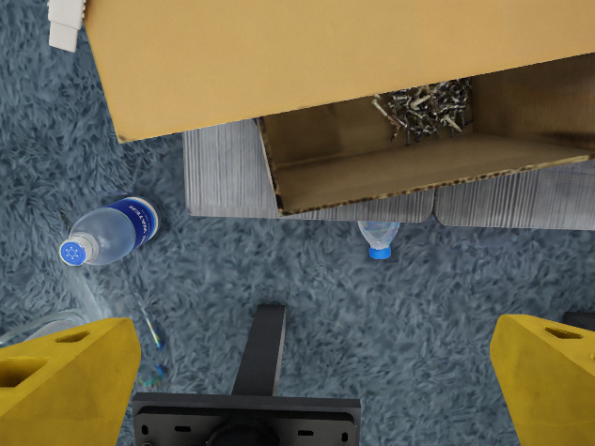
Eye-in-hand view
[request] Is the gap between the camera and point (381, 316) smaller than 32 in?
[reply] yes
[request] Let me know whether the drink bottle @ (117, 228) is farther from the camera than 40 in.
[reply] no
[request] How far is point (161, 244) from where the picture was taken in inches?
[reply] approx. 22.9 in
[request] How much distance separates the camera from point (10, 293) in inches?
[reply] approx. 24.0 in
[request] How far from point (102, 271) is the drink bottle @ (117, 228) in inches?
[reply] approx. 7.1 in
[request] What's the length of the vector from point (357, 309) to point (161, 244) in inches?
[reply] approx. 12.2 in
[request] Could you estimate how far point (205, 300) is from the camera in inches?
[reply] approx. 23.4 in
